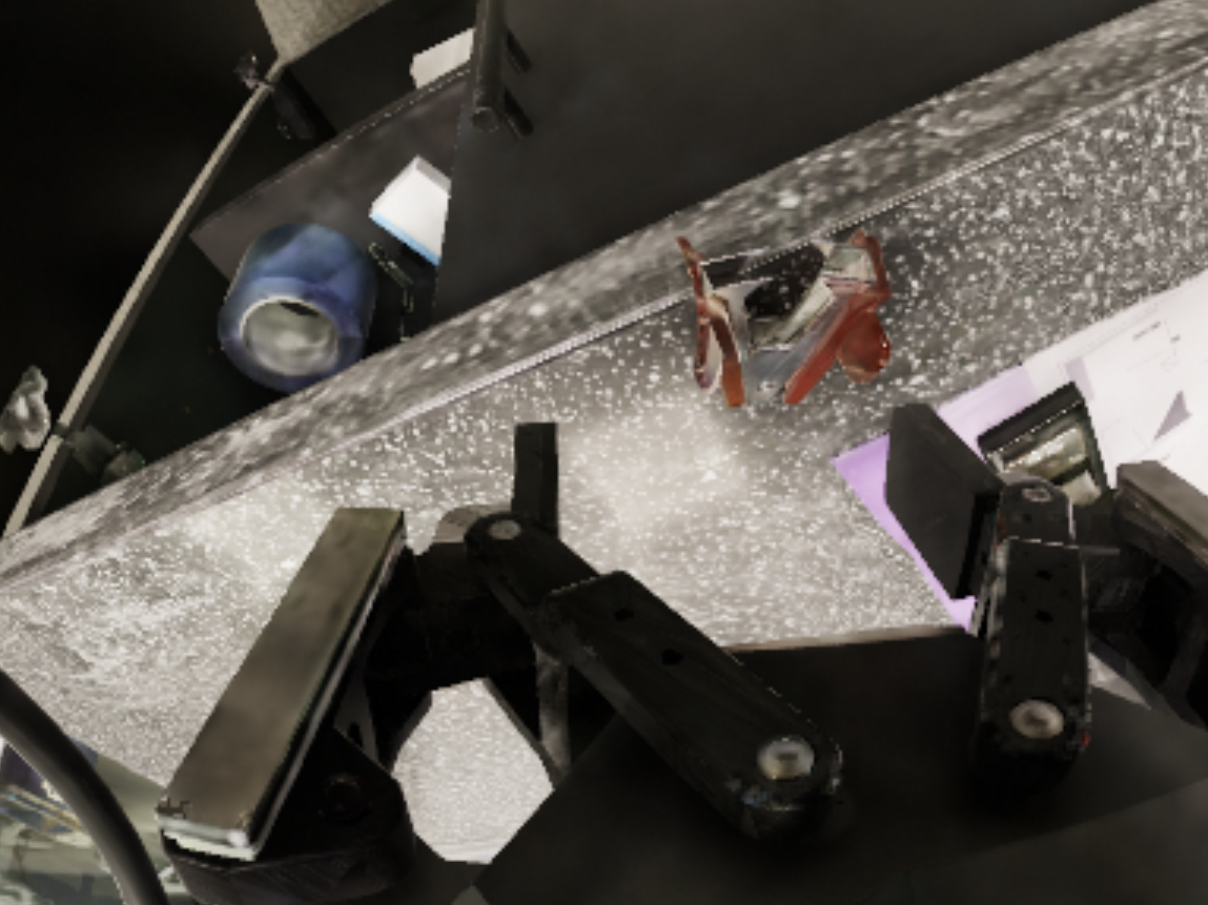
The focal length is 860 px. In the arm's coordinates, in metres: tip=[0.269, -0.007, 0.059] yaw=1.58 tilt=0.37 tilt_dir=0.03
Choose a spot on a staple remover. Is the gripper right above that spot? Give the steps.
Staple remover: pixel (790, 361)
Going straight down, the gripper lands at: (707, 382)
Gap right in the image: about 0.024 m
Gap up in the image: about -0.010 m (as if seen from straight overhead; perspective puts the point's pixel above the landing spot)
Image right, in the arm's axes = (cos(yaw), sin(yaw)) = (cos(1.58), sin(1.58)) = (-0.009, 1.000)
Image up, in the arm's axes = (-sin(yaw), cos(yaw)) = (-1.000, -0.009)
Move = gap right * image right + gap up * image up = 0.024 * (-0.009, 1.000) + (-0.010) * (-1.000, -0.009) = (0.010, 0.024) m
Target = tip + move = (0.269, -0.007) + (0.010, 0.024) = (0.279, 0.017) m
Distance to move = sqrt(0.010^2 + 0.024^2) = 0.026 m
Lined up (within 0.02 m)? 0.026 >= 0.02, so no
